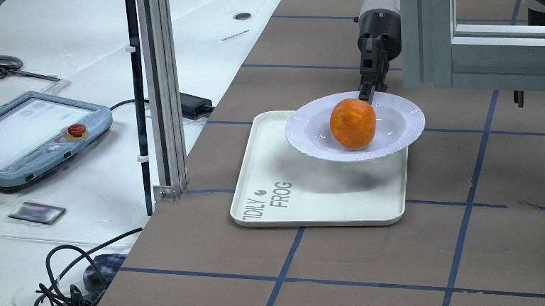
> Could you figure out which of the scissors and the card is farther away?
the scissors
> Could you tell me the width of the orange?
0.07 metres
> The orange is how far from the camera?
2.36 metres
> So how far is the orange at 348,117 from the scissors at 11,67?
0.99 metres
